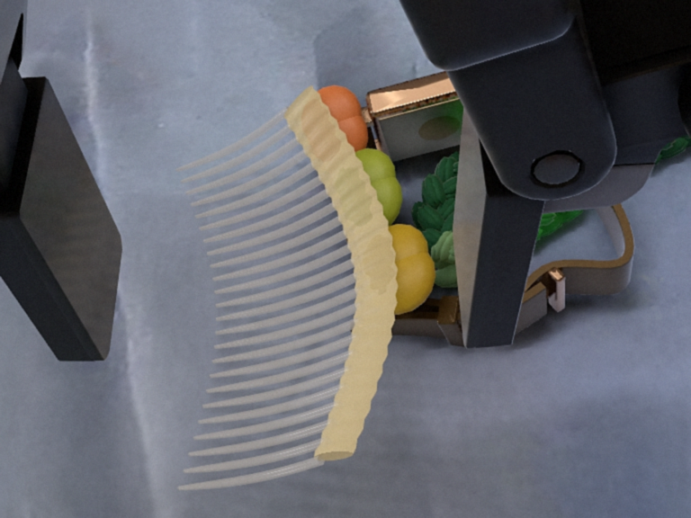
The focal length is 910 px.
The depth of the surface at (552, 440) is one hundred seventy-six millimetres.
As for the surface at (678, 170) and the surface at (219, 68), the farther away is the surface at (219, 68).
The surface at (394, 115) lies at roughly one hundred ninety-nine millimetres from the camera.
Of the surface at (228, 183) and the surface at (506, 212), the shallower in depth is the surface at (506, 212).
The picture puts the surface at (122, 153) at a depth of two hundred twenty-seven millimetres.
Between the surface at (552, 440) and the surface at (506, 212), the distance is eighty-five millimetres.
